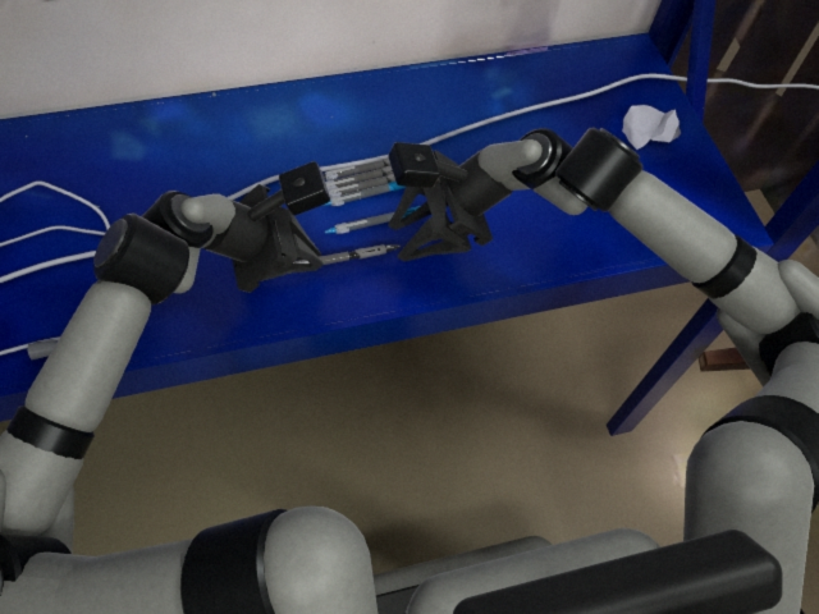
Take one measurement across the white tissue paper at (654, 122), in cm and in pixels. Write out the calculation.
True size ≈ 7.7 cm
Edges: (622, 130), (677, 117)
Size in pixels = sqrt((677 - 622)^2 + (130 - 117)^2) = 57 px
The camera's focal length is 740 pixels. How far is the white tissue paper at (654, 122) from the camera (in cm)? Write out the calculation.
Distance = focal length * true size / size in pixels = 740 * 7.7 / 57 = 100.0 cm
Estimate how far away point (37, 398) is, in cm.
59.0
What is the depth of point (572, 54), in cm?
109.5
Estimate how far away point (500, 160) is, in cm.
74.0
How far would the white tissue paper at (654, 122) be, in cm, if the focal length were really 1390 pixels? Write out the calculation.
Distance = focal length * true size / size in pixels = 1390 * 7.7 / 57 = 187.8 cm
